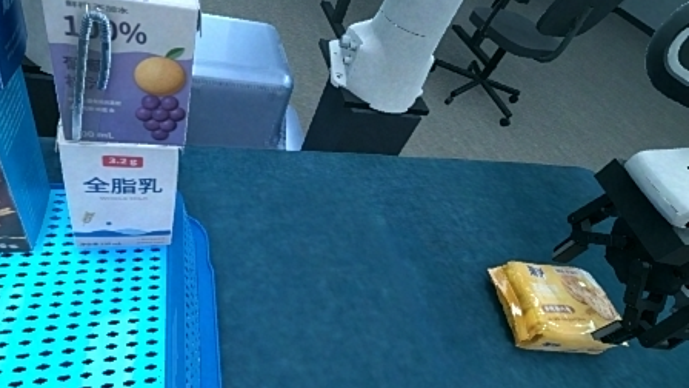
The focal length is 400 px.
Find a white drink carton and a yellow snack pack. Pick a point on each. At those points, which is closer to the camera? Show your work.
White drink carton: at (111, 207), depth ~ 25.7 cm
Yellow snack pack: at (537, 297), depth ~ 43.9 cm
Comparison: 25.7 < 43.9
Closer to the camera: white drink carton
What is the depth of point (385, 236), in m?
0.508
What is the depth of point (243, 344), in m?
0.371
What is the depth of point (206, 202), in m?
0.470
